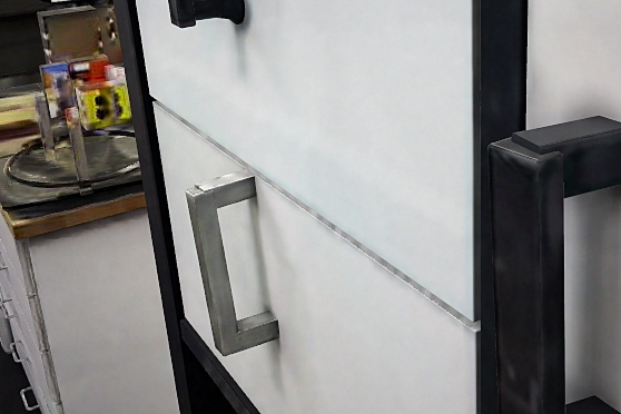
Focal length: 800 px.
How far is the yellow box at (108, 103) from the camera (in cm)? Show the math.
Physical size ≈ 13.2 cm
Edges: (79, 109), (126, 100)
Apparent size = √((126 - 79)² + (109 - 100)²) = 48 px
Distance from the camera = focal length · physical size / apparent size = 800 · 13.2 / 48 = 220.0 cm
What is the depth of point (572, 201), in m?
0.201
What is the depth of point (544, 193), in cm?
16.9
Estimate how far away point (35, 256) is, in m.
1.757
